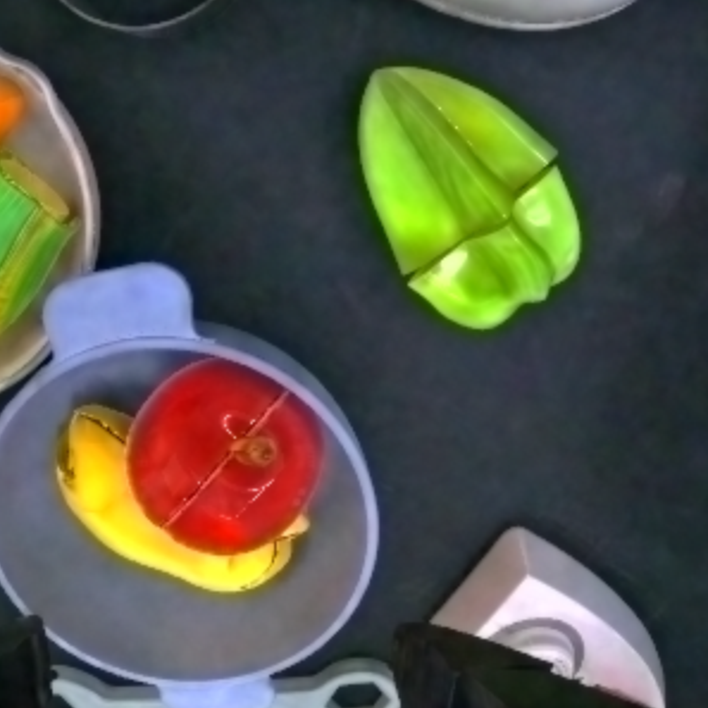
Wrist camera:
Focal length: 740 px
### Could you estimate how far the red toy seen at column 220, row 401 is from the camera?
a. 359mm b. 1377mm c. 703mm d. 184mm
d

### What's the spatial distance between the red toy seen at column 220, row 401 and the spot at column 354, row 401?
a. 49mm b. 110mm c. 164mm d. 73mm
d

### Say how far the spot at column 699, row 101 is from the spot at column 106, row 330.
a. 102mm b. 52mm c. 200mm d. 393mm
c

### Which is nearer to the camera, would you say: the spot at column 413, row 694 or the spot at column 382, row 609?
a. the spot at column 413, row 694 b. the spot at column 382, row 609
a

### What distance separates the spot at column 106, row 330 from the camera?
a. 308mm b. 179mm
b

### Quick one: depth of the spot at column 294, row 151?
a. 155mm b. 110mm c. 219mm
c

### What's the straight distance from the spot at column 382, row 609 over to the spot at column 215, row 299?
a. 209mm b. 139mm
b

